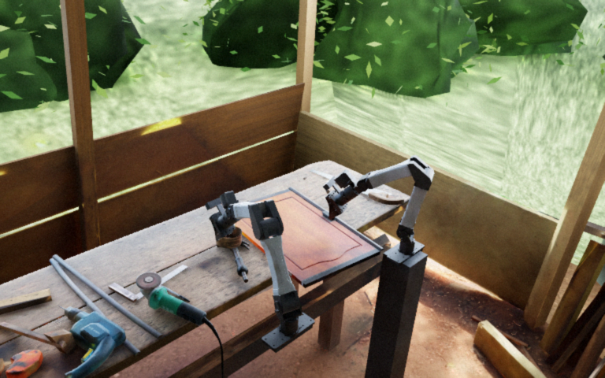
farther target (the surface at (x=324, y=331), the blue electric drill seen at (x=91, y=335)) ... the surface at (x=324, y=331)
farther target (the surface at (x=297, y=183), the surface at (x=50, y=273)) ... the surface at (x=297, y=183)
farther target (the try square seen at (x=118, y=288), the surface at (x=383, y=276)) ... the surface at (x=383, y=276)
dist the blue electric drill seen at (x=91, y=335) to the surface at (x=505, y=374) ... 201 cm
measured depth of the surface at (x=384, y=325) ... 242 cm
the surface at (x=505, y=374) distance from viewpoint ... 264 cm
